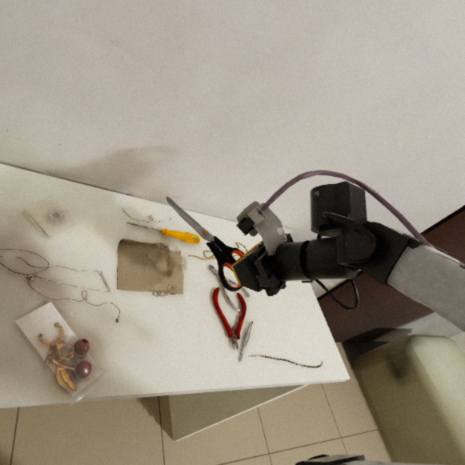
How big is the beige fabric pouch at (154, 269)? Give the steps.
Actual span ≈ 12.7 cm
Opposite edges: (117, 264), (183, 273)
Span in pixels = √((183 − 117)² + (273 − 264)²) = 67 px
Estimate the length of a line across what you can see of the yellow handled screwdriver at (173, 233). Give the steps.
Actual span ≈ 15.8 cm
Opposite edges: (126, 222), (200, 240)
Span in pixels = √((200 − 126)² + (240 − 222)²) = 76 px
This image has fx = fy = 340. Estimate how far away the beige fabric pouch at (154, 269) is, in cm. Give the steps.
Depth = focal length × actual span ÷ span in pixels = 340 × 12.7 ÷ 67 = 64.4 cm
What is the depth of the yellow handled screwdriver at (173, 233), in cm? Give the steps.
Depth = focal length × actual span ÷ span in pixels = 340 × 15.8 ÷ 76 = 70.7 cm
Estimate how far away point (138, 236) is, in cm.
64.4
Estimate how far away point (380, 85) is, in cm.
60.6
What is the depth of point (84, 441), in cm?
101.3
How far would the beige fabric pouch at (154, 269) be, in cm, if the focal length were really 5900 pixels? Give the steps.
Depth = focal length × actual span ÷ span in pixels = 5900 × 12.7 ÷ 67 = 1118.4 cm
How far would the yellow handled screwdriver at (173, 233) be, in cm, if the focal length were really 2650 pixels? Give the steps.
Depth = focal length × actual span ÷ span in pixels = 2650 × 15.8 ÷ 76 = 550.9 cm
